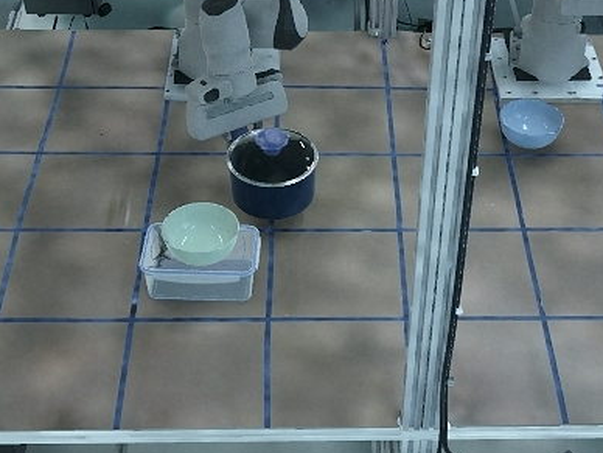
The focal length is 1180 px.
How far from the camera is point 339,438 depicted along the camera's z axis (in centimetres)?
192.3

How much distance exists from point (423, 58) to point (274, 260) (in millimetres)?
770

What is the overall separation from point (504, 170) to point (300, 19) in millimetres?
532

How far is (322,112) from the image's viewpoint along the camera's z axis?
8.362 feet

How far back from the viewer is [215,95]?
7.207 ft

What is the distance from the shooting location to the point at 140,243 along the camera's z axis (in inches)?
87.66

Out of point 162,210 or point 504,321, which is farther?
point 162,210

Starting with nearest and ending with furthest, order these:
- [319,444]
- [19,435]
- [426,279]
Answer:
1. [426,279]
2. [19,435]
3. [319,444]

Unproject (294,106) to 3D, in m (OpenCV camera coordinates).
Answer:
(-0.015, -0.261, 2.566)

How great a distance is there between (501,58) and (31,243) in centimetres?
115.0

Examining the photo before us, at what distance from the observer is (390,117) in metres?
2.536

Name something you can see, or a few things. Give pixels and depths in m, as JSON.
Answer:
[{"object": "blue bowl", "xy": [516, 120], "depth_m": 2.500}, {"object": "dark blue saucepan", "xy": [289, 196], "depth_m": 2.184}, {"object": "green bowl", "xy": [204, 245], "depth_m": 2.102}]

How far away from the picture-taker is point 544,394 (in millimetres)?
1940

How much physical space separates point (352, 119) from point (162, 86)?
0.434 meters

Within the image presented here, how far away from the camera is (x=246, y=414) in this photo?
191.2 centimetres

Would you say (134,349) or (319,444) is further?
(319,444)

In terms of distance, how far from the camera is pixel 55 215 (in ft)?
7.509

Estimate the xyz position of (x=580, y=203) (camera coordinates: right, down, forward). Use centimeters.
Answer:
(55.5, -4.6, 231.6)
